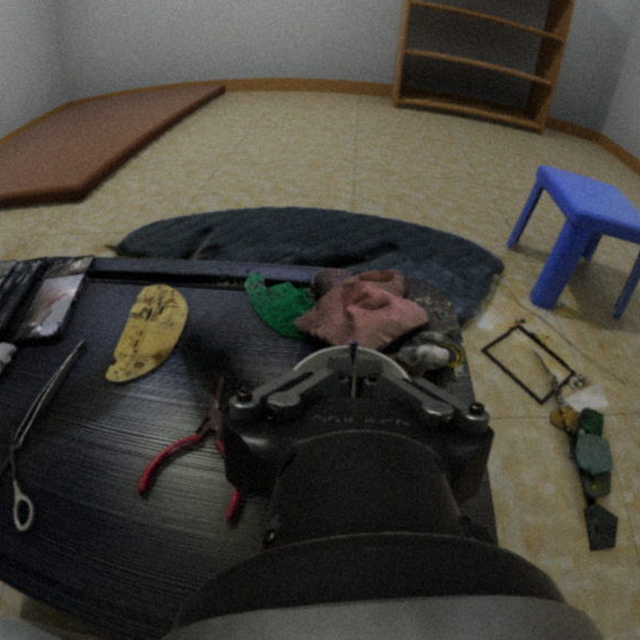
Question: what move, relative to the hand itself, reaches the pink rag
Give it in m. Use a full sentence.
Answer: I can touch the pink rag with my fingertips by moving 0.004 m right, 0.011 m up and 0.095 m forward.

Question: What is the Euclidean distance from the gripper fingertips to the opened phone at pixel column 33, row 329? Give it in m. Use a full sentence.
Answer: The gap from the gripper tips to the opened phone at pixel column 33, row 329 is around 0.367 m.

